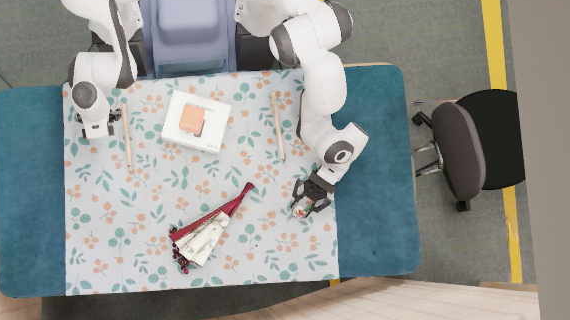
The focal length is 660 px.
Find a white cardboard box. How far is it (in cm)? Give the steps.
Location: (214, 120)
Edges: (167, 113), (225, 129)
Apparent size = √((225 - 167)² + (129 - 113)²) = 60 px
Physical size ≈ 20.3 cm
Distance from the camera = focal length × physical size / apparent size = 660 × 20.3 / 60 = 223.3 cm
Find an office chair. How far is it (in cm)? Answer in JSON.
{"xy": [479, 127], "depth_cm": 255.2}
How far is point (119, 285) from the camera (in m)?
2.215
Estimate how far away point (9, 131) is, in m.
2.260
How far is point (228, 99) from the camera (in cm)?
225.7
